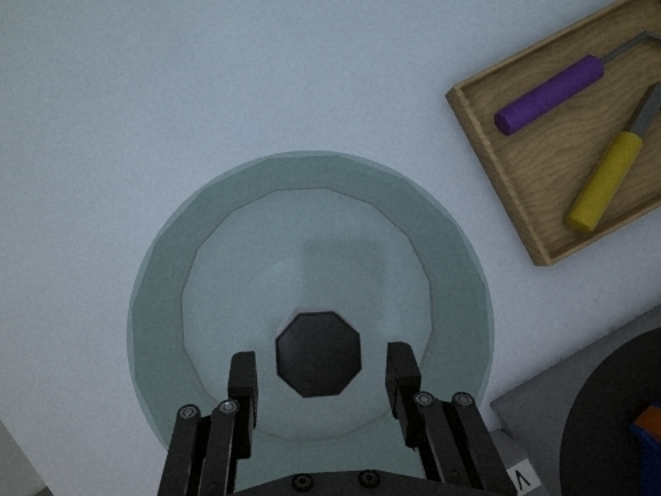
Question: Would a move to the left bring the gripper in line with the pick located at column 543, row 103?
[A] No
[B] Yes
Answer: [A] No

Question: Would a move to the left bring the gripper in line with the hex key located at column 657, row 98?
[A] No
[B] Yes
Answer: [A] No

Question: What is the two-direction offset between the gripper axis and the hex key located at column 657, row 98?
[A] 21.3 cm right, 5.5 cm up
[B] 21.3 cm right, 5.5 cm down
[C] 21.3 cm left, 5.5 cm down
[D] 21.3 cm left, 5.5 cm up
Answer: [A] 21.3 cm right, 5.5 cm up

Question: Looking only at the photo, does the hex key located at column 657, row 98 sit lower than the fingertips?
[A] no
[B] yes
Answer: [A] no

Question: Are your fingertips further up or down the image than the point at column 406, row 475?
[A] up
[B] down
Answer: [A] up

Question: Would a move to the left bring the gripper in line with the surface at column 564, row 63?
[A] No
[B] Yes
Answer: [A] No

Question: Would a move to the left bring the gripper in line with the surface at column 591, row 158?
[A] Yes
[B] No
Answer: [B] No

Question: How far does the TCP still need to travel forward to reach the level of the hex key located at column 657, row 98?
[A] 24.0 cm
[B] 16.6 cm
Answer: [B] 16.6 cm

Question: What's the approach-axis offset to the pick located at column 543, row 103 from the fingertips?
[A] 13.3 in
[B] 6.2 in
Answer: [B] 6.2 in

